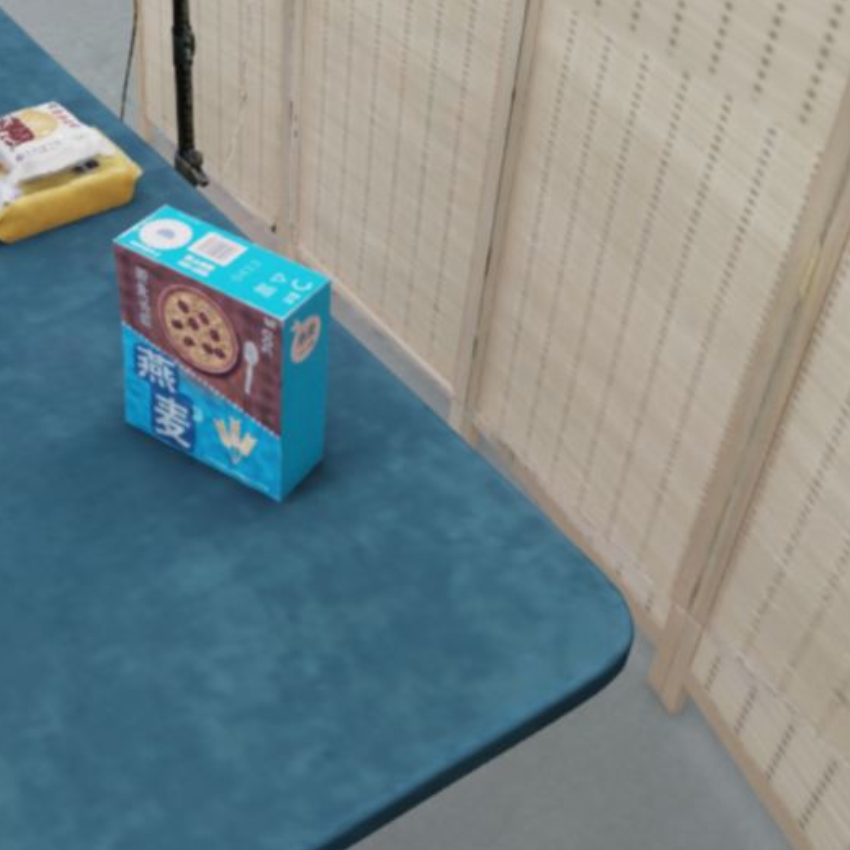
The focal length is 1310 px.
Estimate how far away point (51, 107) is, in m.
1.140
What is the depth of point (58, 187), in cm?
110.1
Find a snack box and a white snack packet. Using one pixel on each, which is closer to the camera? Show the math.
Snack box: pixel (239, 299), depth ~ 80.1 cm
White snack packet: pixel (8, 138), depth ~ 109.5 cm
Depths: 80.1 < 109.5
Closer: snack box
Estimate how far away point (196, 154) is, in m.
1.896
